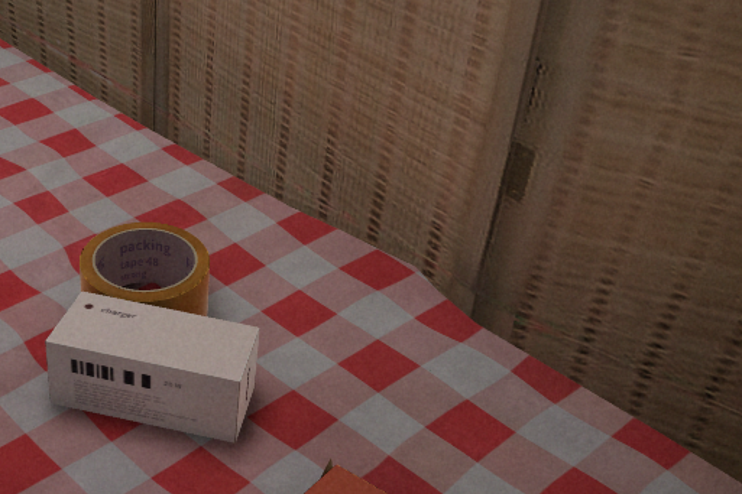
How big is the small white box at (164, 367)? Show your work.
True span ≈ 15.2 cm
Edge pixels: (45, 342), (254, 386)
Span in pixels = √((254 − 45)² + (386 − 342)²) = 214 px
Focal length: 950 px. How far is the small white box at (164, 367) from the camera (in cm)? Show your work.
Depth = focal length × true span / span in pixels = 950 × 15.2 / 214 = 67.5 cm
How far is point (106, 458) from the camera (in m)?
0.665
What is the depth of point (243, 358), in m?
0.669
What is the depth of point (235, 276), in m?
0.842
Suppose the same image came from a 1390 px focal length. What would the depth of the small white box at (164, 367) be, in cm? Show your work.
Depth = focal length × true span / span in pixels = 1390 × 15.2 / 214 = 98.7 cm
